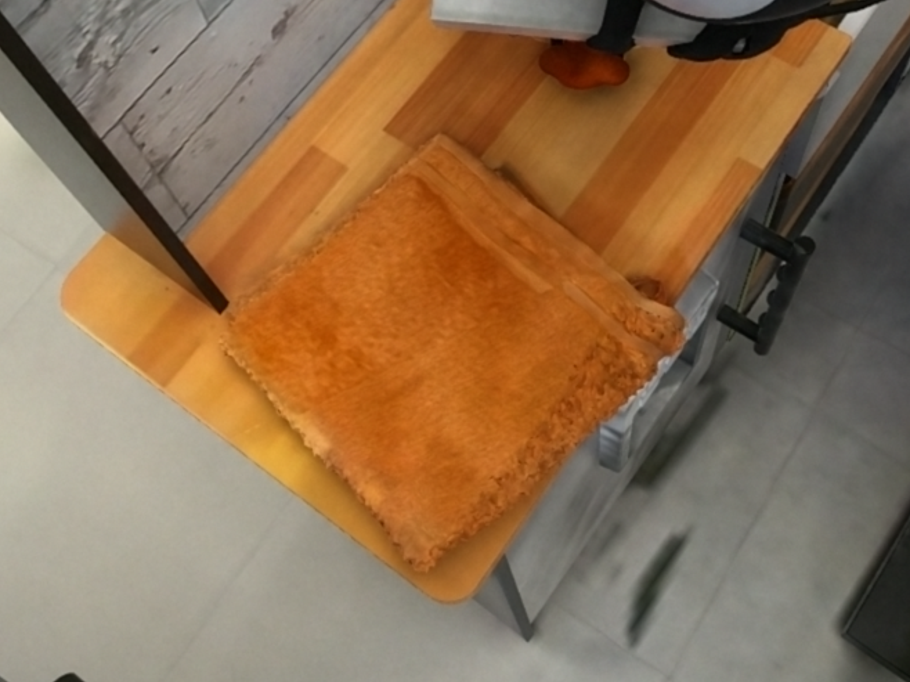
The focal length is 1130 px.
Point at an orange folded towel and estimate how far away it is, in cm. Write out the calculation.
Location: (429, 394)
Endpoints: (315, 456), (570, 232)
Size in pixels = sqrt((570 - 315)^2 + (456 - 232)^2) = 339 px
Real size: about 17.6 cm
Distance = focal length * real size / size in pixels = 1130 * 17.6 / 339 = 58.7 cm
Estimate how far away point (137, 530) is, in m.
1.166
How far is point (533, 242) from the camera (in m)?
0.601
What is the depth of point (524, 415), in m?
0.566
